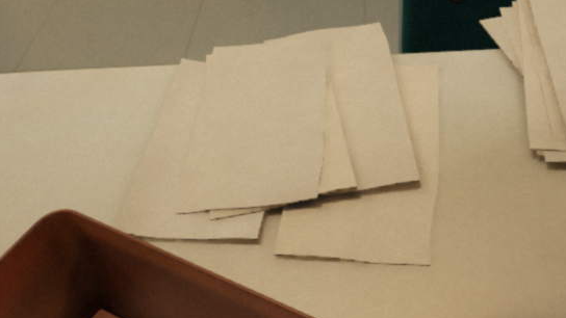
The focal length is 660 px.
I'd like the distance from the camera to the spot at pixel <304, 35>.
23.7 inches
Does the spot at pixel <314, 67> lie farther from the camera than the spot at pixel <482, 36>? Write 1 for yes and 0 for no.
0
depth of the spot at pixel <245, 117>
20.6 inches
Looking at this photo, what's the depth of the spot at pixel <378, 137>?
19.2 inches
